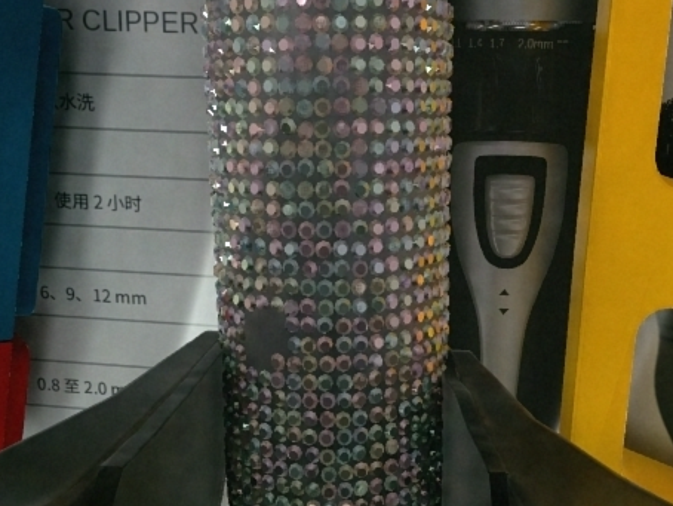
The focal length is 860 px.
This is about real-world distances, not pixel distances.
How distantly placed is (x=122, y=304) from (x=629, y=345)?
10.0 centimetres

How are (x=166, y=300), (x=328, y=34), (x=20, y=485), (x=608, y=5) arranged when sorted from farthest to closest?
(x=166, y=300)
(x=608, y=5)
(x=328, y=34)
(x=20, y=485)

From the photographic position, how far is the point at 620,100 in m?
0.136

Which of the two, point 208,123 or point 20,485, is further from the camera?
point 208,123

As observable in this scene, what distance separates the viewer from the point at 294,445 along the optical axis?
0.126 meters

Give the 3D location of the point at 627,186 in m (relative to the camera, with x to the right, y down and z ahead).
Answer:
(0.047, -0.011, 0.138)

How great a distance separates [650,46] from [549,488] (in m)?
0.079

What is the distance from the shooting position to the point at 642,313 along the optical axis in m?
0.143

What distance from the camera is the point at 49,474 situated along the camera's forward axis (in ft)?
0.279

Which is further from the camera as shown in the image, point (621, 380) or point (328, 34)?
point (621, 380)

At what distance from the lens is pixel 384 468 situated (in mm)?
127

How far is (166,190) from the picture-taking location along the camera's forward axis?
172 millimetres

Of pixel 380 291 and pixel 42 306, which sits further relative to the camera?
pixel 42 306

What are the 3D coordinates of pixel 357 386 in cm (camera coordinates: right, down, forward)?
(0.3, 1.9, 12.3)

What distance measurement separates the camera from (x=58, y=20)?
15.5cm

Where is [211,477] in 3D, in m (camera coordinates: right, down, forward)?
(-0.019, 0.034, 0.131)

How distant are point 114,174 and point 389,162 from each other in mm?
74

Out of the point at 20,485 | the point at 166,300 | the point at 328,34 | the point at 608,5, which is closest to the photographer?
the point at 20,485

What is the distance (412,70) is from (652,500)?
66mm

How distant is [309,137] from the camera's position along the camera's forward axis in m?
0.117

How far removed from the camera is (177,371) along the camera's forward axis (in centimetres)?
12.3

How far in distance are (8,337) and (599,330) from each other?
10.8 cm
